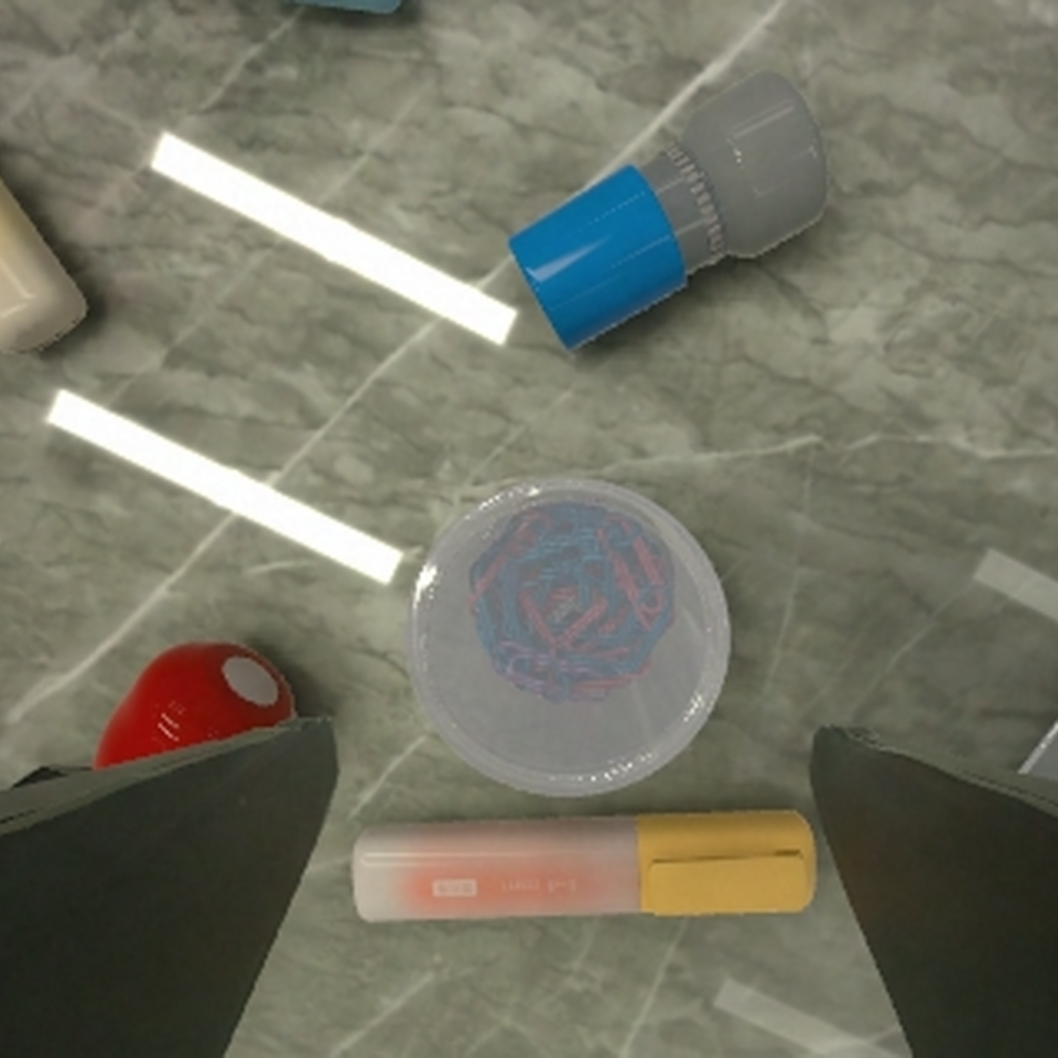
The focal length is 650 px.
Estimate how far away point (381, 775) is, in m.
0.175
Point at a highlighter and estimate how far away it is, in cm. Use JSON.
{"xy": [464, 861], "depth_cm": 16.2}
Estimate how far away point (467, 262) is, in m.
0.160
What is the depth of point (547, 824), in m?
0.168
